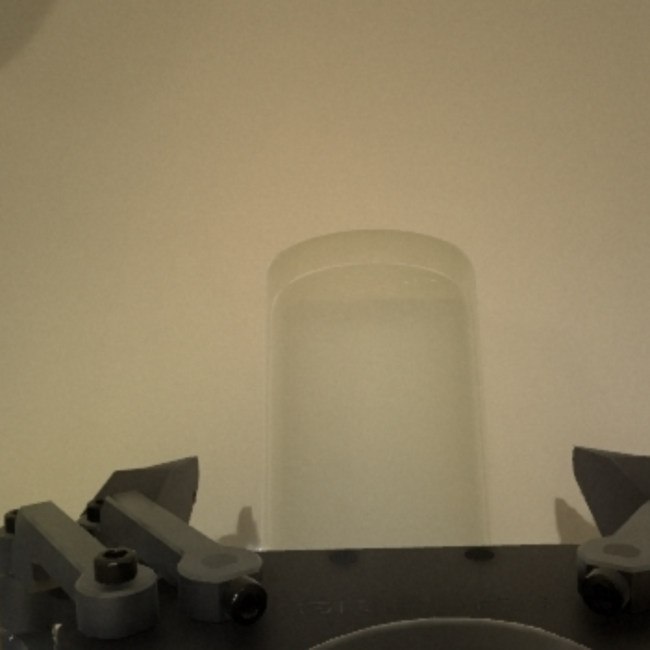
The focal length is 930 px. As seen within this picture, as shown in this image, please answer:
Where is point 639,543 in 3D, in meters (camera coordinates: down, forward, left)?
(0.029, 0.125, -0.041)

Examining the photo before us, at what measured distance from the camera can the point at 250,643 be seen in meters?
0.114

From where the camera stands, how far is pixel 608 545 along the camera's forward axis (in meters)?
0.124

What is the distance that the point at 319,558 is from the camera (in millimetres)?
139

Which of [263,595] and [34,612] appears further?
[34,612]

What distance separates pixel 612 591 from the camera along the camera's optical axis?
0.115m

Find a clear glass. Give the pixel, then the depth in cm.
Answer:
[345, 384], 23.7 cm

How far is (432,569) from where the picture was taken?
13.4 cm

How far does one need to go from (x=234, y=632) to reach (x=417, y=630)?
35mm

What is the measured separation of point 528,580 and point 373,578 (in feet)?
0.070

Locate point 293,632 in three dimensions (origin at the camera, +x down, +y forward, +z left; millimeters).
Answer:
(38, 116, 4)

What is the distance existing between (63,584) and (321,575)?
35 mm

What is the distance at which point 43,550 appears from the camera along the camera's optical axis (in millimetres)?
136

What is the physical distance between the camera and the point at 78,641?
115 millimetres

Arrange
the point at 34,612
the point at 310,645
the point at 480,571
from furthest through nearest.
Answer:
the point at 34,612 → the point at 480,571 → the point at 310,645

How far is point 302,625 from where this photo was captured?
11.8 centimetres

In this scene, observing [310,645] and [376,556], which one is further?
[376,556]

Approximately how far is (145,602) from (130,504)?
3.2 centimetres
